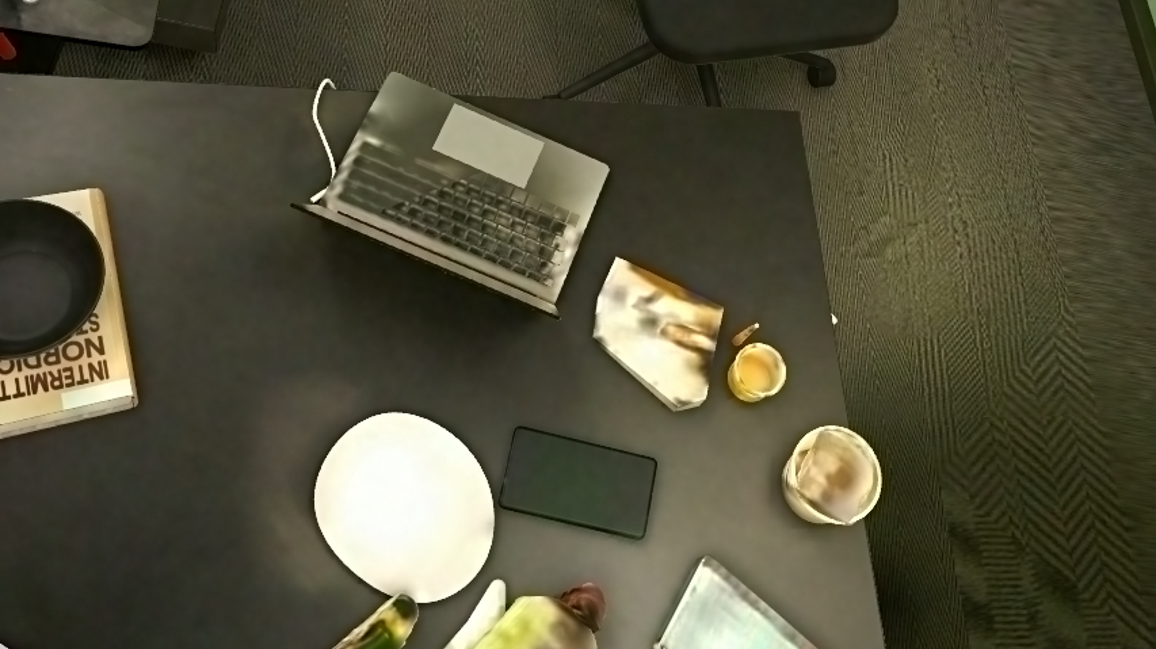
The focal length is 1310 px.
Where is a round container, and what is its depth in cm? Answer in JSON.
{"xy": [824, 458], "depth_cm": 152.7}
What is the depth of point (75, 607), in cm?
130.8
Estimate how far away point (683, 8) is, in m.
2.172
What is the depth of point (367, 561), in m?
1.403
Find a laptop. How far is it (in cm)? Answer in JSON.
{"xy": [481, 217], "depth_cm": 160.7}
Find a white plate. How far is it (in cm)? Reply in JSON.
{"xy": [418, 474], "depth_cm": 146.0}
